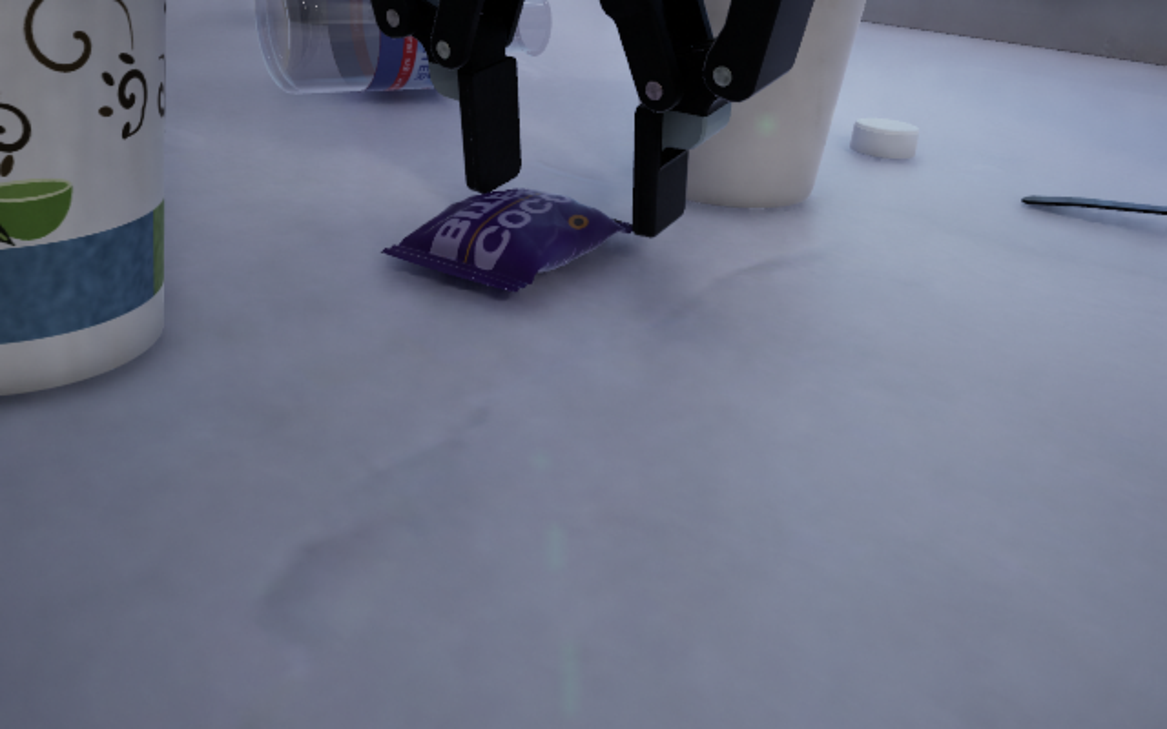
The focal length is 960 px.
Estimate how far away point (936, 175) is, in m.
0.407
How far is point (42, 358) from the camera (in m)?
0.183
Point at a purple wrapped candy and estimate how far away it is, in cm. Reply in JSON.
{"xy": [522, 239], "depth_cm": 25.2}
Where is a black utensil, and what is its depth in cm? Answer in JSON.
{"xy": [1051, 201], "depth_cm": 36.6}
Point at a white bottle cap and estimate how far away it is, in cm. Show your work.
Pixel: (868, 143)
Endpoints: (851, 133), (916, 143)
Apparent size = √((916 - 851)² + (143 - 133)²) = 66 px
Physical size ≈ 2.8 cm
Depth = focal length × physical size / apparent size = 960 × 2.8 / 66 = 40.7 cm
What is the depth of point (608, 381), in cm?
21.0
